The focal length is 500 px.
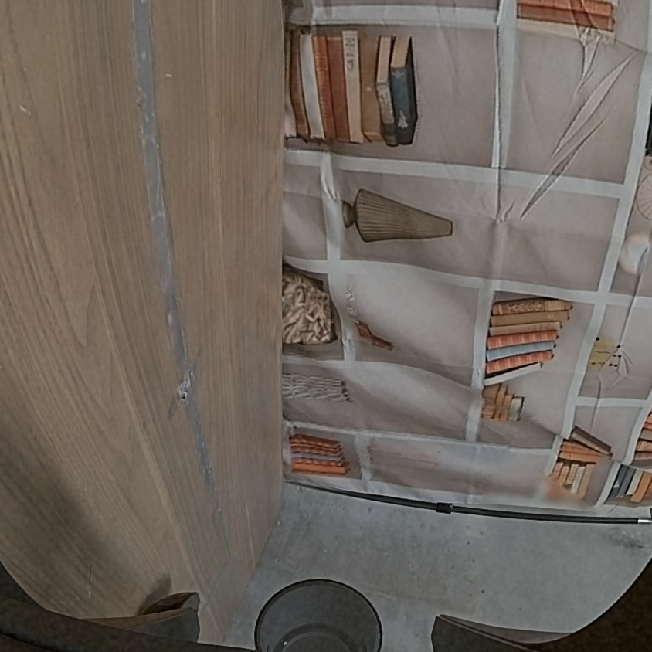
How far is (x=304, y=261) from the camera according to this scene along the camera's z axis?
2.144ft

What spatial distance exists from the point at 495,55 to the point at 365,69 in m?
0.137

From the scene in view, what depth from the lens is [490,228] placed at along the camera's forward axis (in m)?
0.554

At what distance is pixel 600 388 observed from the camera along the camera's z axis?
67.9cm

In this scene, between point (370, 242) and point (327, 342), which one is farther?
point (327, 342)

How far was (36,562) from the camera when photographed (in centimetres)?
26.9

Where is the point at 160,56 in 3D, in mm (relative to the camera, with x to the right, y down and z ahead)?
(-111, -176, 280)

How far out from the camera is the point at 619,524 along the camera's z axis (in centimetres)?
102.5

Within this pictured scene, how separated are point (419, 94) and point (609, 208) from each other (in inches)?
10.15

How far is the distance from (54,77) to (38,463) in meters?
0.222

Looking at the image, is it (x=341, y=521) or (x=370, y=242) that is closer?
(x=370, y=242)

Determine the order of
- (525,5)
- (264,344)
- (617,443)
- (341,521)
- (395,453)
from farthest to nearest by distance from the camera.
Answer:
(341,521), (395,453), (617,443), (264,344), (525,5)

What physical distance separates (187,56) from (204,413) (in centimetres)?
35.4

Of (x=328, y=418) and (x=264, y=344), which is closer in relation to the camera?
(x=264, y=344)

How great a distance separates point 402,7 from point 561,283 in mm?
380

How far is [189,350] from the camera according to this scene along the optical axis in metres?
0.445

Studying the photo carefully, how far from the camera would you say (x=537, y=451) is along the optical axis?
0.827 m

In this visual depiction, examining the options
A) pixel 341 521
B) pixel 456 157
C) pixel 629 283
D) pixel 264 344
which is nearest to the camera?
pixel 456 157

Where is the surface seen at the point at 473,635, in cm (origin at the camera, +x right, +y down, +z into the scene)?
(3.6, 7.6, 10.2)

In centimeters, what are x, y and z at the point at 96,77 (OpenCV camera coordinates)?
(-12.9, -13.5, 23.0)

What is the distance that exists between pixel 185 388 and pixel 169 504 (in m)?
0.131

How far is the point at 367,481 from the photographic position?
39.35 inches

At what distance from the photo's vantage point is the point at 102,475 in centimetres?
33.8
